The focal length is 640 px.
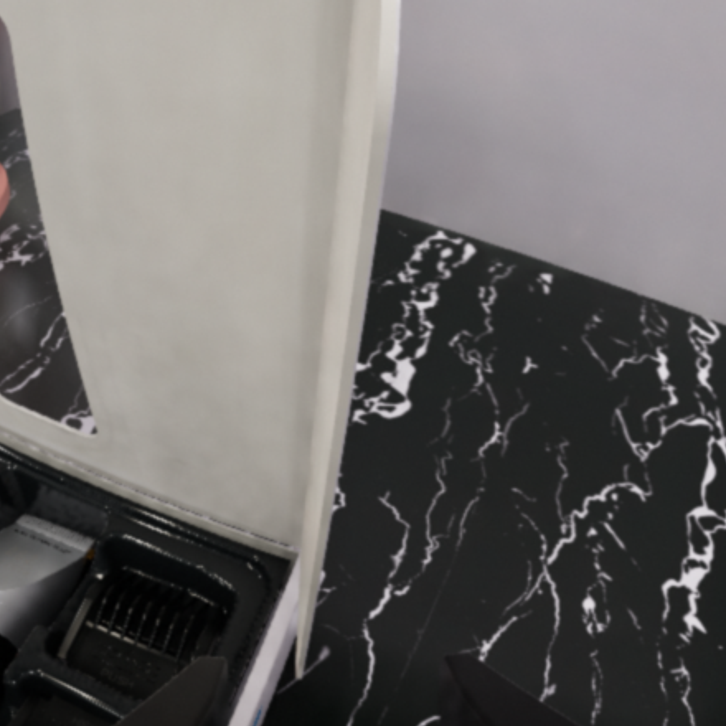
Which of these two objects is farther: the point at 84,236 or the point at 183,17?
the point at 84,236

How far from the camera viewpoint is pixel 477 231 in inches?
20.46

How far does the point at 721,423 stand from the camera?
0.378 metres

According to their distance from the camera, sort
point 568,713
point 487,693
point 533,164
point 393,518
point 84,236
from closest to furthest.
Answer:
point 487,693
point 84,236
point 568,713
point 393,518
point 533,164

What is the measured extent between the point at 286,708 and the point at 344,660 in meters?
0.032

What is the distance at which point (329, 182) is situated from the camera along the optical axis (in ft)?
0.369

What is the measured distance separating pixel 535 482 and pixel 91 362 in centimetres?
23.8

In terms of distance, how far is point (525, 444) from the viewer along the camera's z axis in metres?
0.348

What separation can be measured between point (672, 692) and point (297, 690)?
0.541 ft

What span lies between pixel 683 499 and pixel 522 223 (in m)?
0.261

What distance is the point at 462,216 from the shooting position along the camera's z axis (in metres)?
0.516

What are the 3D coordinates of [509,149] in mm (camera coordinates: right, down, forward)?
(114, -161, 465)

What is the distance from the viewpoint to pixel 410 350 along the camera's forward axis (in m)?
0.395

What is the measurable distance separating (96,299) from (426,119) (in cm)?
38.4

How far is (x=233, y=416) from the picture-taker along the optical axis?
0.170m

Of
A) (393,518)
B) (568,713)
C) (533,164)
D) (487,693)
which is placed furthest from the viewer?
(533,164)

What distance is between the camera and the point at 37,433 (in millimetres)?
215

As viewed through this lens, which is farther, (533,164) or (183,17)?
(533,164)

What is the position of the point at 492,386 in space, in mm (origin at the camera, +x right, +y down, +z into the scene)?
(77, 15, 380)

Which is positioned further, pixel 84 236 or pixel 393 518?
pixel 393 518

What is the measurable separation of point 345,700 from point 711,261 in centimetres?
41.6

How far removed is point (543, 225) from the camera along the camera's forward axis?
0.494 metres

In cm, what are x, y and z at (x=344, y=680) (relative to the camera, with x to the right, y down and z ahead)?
(-0.5, 12.9, 23.9)
